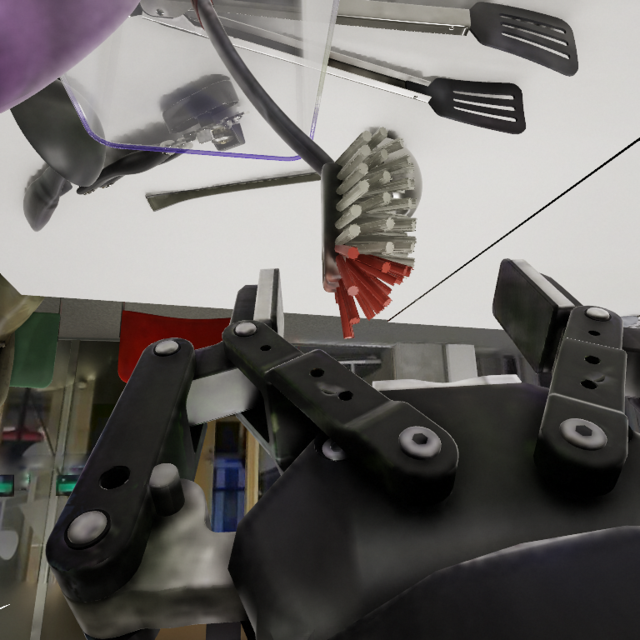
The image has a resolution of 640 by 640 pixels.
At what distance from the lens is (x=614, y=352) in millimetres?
95

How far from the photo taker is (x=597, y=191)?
1.872 feet

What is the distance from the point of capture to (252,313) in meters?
0.135

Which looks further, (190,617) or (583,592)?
(190,617)

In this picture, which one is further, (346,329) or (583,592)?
(346,329)

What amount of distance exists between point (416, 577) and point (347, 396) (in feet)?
0.107

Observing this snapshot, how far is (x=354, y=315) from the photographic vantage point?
0.188 m

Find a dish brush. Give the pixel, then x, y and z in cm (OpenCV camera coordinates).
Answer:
(364, 251), at (1.8, -2.8, 18.9)

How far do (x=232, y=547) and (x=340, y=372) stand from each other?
0.118 ft

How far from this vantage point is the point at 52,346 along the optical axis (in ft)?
5.334

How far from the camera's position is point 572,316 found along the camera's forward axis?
11.8 cm

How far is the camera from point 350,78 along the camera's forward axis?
1.196ft

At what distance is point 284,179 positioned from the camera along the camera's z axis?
0.524 metres

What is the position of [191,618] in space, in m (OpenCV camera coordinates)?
(-0.020, 0.046, 0.072)

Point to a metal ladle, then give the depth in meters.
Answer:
(157, 200), 0.562 meters

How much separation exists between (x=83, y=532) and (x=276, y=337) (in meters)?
0.058

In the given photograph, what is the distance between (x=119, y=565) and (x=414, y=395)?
0.059 meters

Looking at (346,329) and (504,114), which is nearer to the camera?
(346,329)

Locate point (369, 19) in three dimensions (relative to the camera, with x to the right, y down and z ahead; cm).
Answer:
(3.3, -20.3, 31.6)
